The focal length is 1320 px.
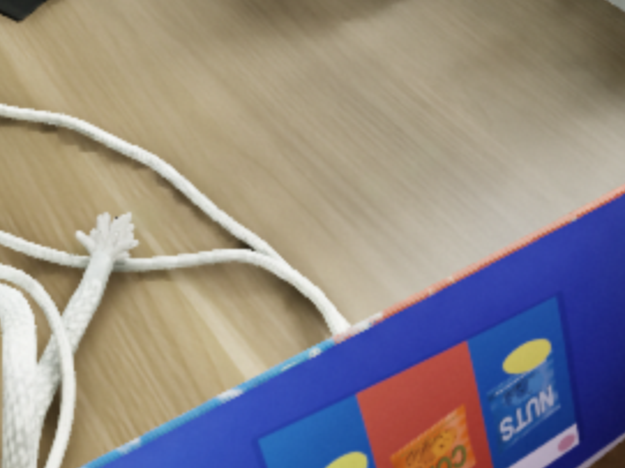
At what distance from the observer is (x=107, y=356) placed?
618mm

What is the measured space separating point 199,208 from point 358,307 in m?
0.11

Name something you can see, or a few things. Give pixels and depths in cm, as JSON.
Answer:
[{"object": "thin white rope", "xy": [79, 261], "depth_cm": 65.6}]

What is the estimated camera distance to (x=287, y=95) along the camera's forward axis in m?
0.73

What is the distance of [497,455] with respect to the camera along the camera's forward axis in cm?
33.9

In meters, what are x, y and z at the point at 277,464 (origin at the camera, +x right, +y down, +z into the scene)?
(-0.008, 0.053, 0.308)

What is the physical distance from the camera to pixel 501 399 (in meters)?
0.33

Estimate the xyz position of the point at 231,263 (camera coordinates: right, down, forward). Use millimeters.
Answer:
(-39, 14, 646)

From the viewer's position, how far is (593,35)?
720 mm

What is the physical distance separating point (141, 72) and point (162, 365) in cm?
21.7

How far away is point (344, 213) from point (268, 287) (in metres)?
0.06

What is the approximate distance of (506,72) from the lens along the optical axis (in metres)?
0.71

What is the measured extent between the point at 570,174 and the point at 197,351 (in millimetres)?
202

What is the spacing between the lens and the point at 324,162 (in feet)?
2.25

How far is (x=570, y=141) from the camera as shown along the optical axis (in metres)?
0.67
